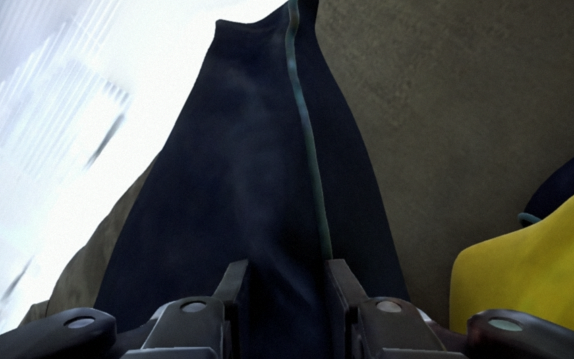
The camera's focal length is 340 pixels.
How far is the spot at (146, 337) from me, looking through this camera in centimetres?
about 6.5 centimeters
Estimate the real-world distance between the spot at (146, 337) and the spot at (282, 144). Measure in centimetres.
about 6.6 centimeters
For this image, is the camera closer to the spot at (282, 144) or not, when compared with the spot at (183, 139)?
yes
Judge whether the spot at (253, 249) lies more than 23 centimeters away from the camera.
no
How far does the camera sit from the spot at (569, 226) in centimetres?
about 13.1 centimeters
